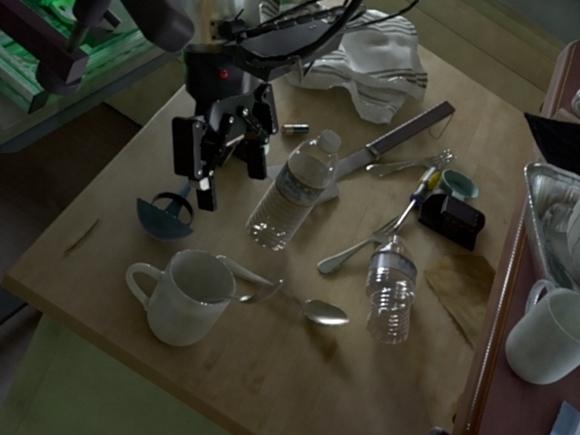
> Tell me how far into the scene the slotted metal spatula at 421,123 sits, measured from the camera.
1.62 metres
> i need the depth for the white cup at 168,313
1.05 metres
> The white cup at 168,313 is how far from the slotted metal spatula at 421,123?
0.73 metres
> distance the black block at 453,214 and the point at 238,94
0.65 metres
